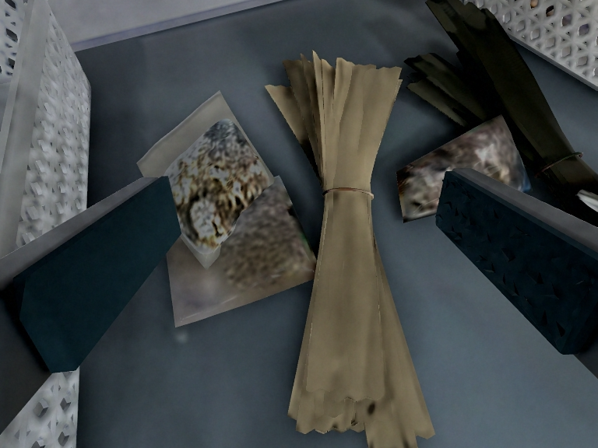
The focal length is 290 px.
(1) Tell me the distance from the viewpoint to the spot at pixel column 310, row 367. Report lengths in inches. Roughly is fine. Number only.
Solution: 5
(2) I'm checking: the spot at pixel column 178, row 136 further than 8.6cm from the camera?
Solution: yes
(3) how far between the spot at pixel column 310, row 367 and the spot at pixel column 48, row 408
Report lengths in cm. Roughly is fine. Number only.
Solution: 10
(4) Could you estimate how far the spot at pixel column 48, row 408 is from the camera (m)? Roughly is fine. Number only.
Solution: 0.11
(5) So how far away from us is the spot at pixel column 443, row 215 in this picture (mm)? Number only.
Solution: 91
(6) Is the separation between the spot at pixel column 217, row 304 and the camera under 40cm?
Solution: yes
